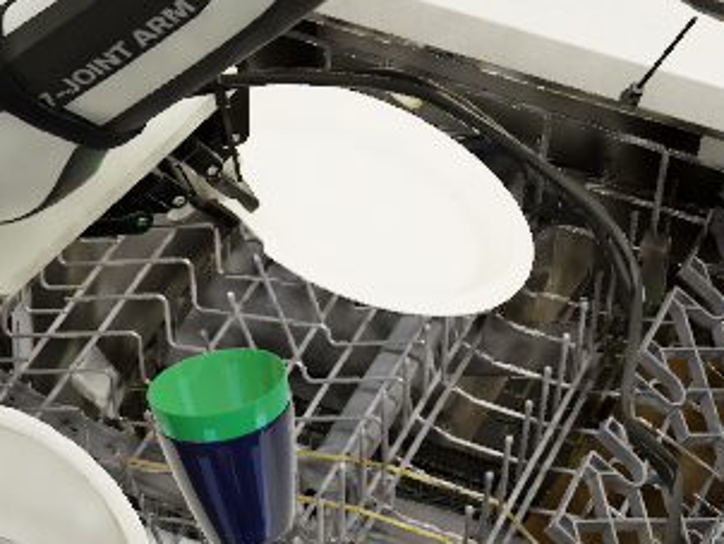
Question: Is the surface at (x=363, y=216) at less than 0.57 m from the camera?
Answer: no

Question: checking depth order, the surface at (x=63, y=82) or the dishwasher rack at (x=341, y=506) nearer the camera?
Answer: the surface at (x=63, y=82)

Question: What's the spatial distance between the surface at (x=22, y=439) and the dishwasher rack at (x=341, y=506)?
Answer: 0.19 m

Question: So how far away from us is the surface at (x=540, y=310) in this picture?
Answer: 2.21 m

